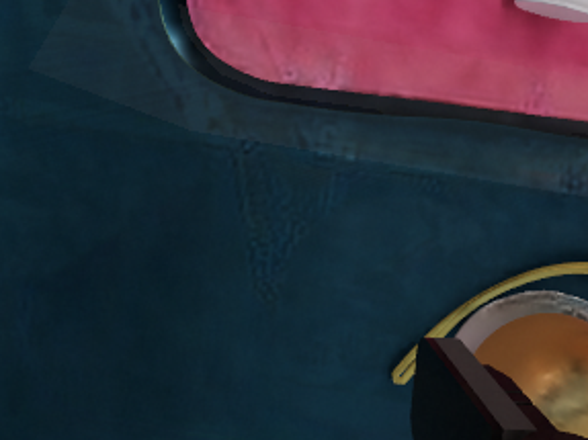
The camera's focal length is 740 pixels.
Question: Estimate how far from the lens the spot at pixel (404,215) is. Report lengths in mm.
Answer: 336

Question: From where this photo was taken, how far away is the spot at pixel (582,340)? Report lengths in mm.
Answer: 326

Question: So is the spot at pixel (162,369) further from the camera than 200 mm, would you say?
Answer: Yes

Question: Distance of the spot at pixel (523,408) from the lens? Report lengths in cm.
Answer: 13.1

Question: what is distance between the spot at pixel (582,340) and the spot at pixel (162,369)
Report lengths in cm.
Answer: 18.0

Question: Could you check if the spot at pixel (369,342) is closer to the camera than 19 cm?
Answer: No

